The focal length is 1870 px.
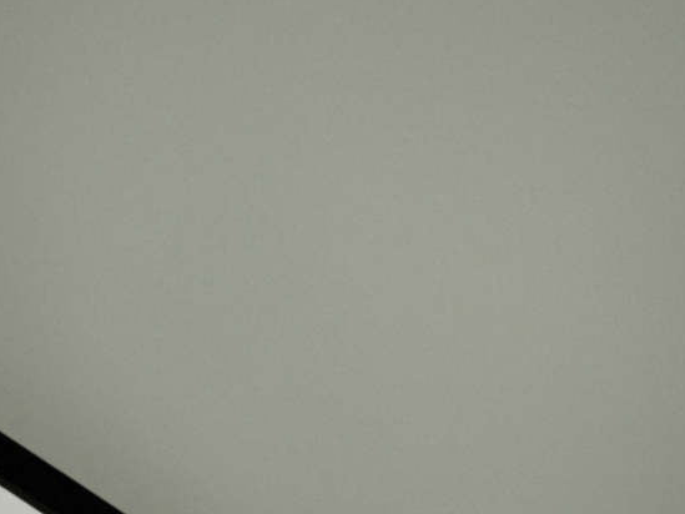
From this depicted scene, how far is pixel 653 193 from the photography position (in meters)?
0.59

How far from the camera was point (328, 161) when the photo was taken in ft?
2.27

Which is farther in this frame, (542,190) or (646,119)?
(542,190)

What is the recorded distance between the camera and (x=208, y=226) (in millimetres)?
752

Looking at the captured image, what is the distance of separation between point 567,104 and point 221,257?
198mm

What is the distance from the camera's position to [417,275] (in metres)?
0.68

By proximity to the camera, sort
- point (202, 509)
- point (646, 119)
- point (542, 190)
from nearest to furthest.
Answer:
point (646, 119), point (542, 190), point (202, 509)

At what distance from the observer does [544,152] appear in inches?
24.36

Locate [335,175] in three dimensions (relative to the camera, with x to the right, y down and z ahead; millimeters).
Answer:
(-3, -30, 692)

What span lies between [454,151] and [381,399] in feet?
0.39

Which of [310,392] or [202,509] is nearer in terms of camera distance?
[310,392]

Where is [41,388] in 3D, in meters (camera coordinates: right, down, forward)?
(-0.142, 0.062, 0.879)

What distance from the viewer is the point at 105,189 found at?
0.79 metres

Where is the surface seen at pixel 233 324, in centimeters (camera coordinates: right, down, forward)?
(-4.4, 2.8, 76.4)

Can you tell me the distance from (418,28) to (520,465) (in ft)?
0.54

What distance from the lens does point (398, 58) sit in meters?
0.65

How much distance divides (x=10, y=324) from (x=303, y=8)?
0.28 m

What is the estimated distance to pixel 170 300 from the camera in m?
0.79

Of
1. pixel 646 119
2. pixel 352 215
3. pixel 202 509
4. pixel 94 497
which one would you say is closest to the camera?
pixel 646 119

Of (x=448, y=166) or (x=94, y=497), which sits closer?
(x=448, y=166)

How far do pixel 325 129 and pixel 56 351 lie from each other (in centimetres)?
23.2

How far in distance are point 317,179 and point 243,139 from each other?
0.04m

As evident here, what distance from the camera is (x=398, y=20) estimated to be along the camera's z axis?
25.31 inches
